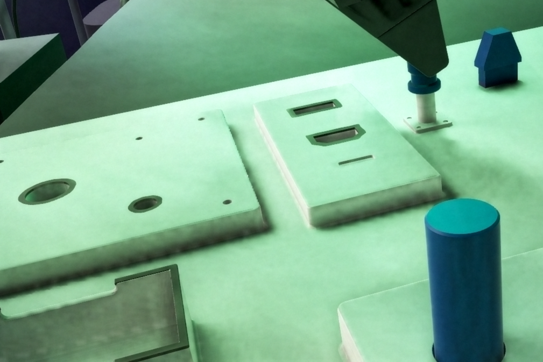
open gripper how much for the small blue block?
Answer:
2.2 centimeters
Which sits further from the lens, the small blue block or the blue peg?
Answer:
The small blue block
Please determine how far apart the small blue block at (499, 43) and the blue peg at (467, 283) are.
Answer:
22.0 centimeters
